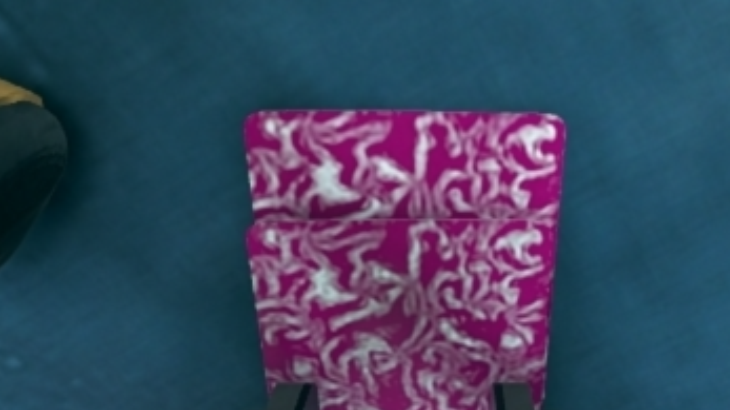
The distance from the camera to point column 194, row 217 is 138 millimetres.
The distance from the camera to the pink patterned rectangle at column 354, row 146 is 126 millimetres.
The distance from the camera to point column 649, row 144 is 120 millimetres.
